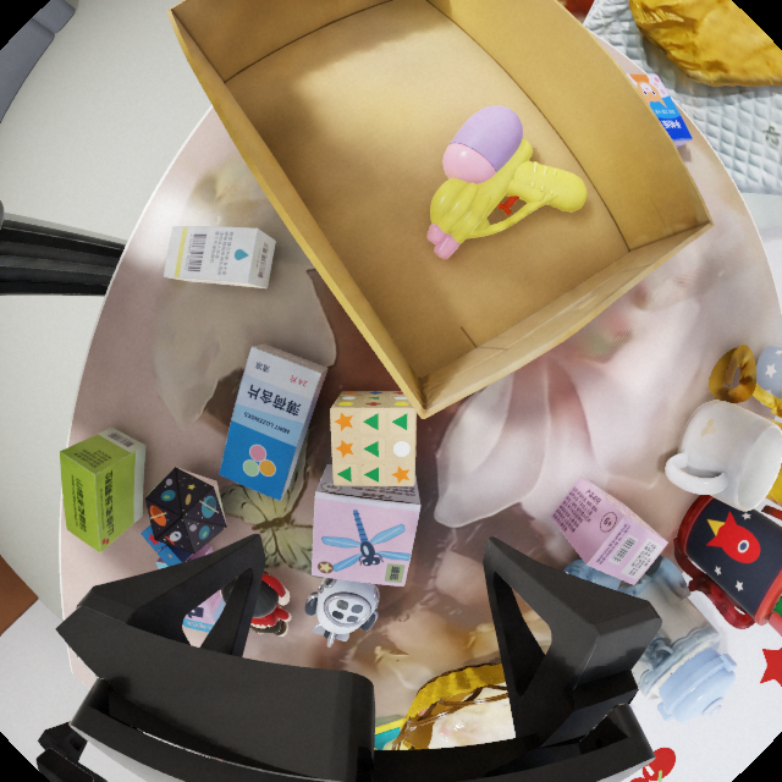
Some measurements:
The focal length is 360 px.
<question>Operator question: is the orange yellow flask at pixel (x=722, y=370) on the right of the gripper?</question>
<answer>yes</answer>
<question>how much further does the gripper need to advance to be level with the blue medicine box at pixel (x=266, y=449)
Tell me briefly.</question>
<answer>10.4 cm in the pointing direction.</answer>
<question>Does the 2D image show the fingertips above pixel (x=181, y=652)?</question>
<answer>Yes.</answer>
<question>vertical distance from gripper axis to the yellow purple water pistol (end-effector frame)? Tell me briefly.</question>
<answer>About 18.5 cm up.</answer>
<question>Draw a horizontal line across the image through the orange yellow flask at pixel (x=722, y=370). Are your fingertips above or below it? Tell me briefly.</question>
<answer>In the image, the fingertips are below the orange yellow flask at pixel (x=722, y=370).</answer>
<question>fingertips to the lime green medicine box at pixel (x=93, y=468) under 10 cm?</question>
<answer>no</answer>
